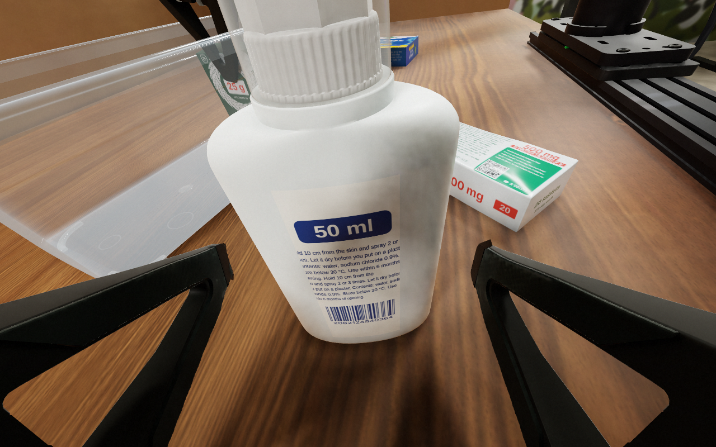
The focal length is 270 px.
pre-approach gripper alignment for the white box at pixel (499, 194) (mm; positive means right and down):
82, -3
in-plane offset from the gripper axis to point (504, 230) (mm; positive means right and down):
87, 18
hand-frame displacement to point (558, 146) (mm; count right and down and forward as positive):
161, -11, 133
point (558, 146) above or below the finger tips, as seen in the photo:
above
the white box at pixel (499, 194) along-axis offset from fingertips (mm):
57
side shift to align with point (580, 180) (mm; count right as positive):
152
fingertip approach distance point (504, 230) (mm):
52
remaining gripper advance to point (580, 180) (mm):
90
